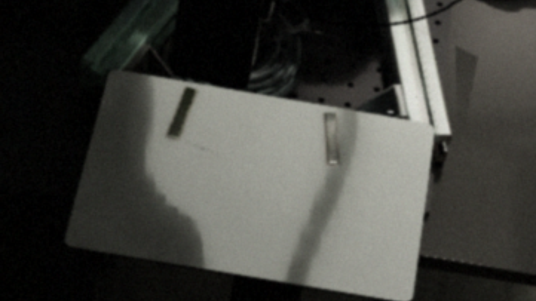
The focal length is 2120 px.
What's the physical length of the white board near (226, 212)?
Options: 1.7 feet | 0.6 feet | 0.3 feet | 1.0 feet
1.0 feet
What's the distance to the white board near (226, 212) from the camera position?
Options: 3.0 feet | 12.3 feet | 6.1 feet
6.1 feet
